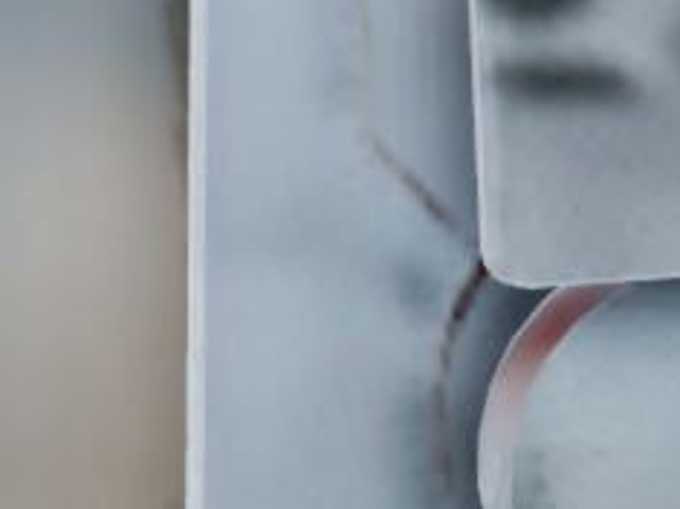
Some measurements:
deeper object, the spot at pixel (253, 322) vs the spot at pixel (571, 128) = the spot at pixel (253, 322)
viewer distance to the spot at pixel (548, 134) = 12.5 cm
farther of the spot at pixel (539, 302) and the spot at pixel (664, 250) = the spot at pixel (539, 302)
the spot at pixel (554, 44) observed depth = 12.5 cm
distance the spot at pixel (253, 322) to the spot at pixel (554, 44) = 2.9 cm
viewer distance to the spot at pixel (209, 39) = 14.6 cm
